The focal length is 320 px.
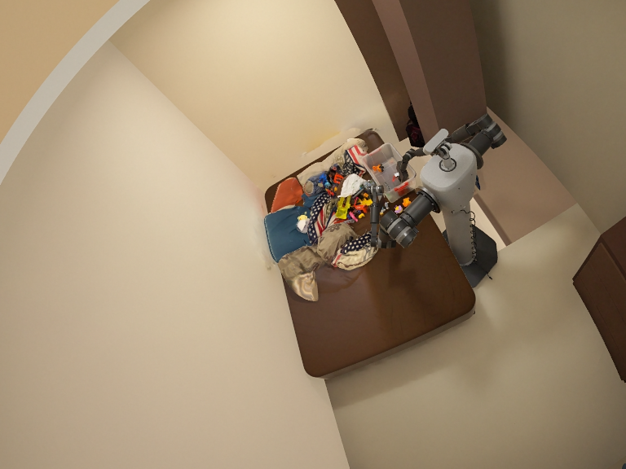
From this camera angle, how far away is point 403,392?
208.6 cm

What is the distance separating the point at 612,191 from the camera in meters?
1.50

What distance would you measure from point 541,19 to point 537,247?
164.4 cm

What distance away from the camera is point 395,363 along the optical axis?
7.288ft

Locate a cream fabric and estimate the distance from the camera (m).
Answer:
[339, 154], 2.717 m

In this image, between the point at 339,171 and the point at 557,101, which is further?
the point at 339,171

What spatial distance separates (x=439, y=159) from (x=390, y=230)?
0.44 m

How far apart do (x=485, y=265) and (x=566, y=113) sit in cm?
128.9

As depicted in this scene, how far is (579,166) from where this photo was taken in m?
1.80

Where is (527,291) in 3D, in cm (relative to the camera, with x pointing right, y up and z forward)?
(157.1, -41.4, 198.3)

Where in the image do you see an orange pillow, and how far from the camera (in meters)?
(289,190), 2.858 meters

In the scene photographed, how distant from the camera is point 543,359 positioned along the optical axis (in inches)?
67.44

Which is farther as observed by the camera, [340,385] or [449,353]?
[340,385]

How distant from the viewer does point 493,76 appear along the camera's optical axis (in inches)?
93.65

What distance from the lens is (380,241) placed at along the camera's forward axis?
193.4 cm

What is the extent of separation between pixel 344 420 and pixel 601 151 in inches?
103.96

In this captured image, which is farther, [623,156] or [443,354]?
[443,354]

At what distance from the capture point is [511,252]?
216.9cm

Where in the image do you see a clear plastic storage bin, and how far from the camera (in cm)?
[381,155], 260.5 cm

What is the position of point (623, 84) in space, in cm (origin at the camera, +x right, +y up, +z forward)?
(161.1, 78.1, 99.2)
